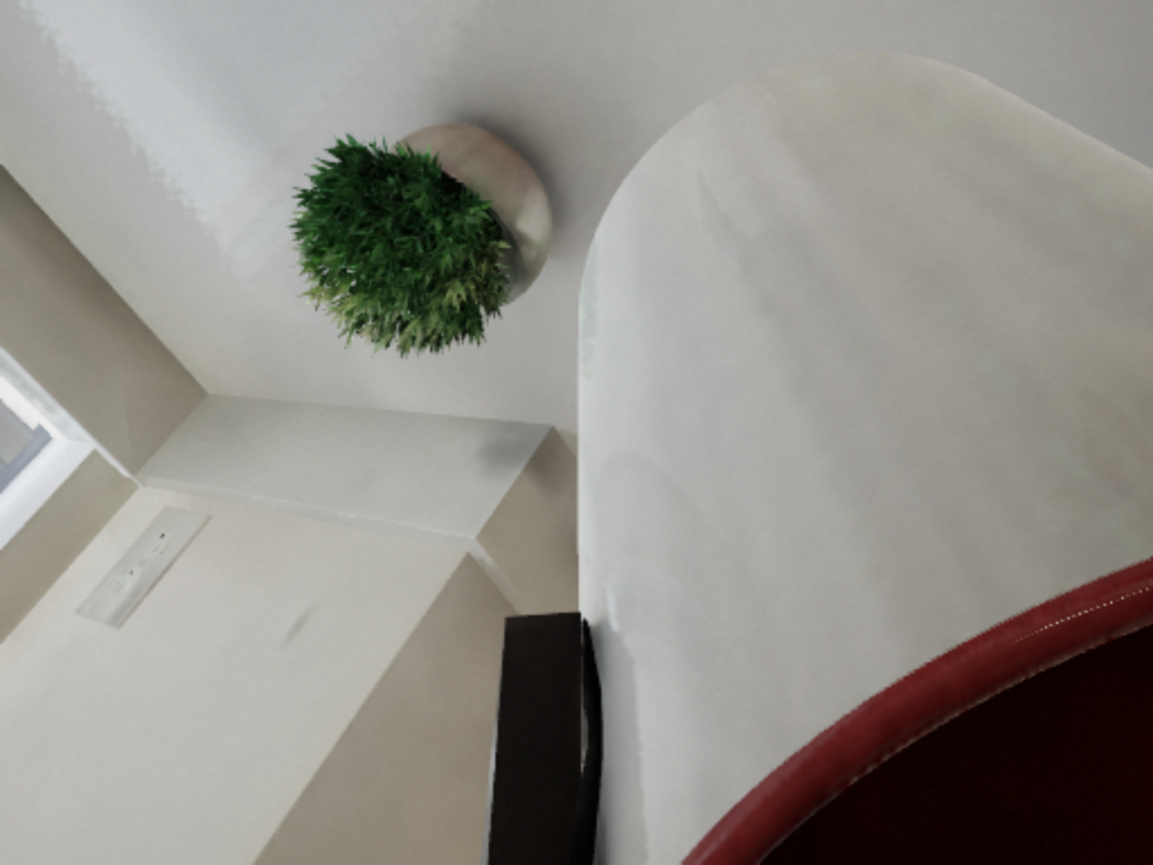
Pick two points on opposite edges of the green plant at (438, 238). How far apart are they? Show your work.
True size ≈ 13.0 cm
Endpoints: (301, 254), (551, 226)
Size in pixels = √((551 - 301)² + (254 - 226)²) = 252 px
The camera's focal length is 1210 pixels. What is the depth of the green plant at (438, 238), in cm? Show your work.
Depth = focal length · true size / size in pixels = 1210 · 13.0 / 252 = 62.4 cm
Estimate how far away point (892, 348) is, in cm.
8.5
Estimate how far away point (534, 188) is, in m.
0.63
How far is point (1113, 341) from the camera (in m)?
0.07
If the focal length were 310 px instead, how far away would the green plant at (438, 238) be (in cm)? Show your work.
Depth = focal length · true size / size in pixels = 310 · 13.0 / 252 = 16.0 cm
